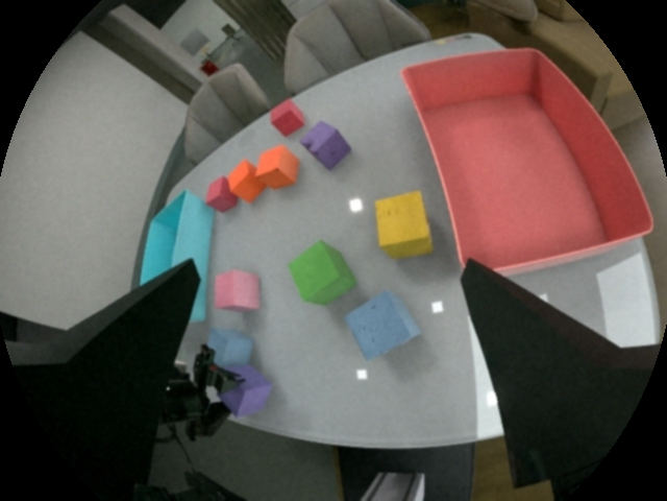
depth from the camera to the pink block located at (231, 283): 36.9 centimetres.
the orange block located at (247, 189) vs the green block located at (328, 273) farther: The orange block.
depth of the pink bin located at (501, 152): 27.0 centimetres.
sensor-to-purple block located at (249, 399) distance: 28.8 centimetres.
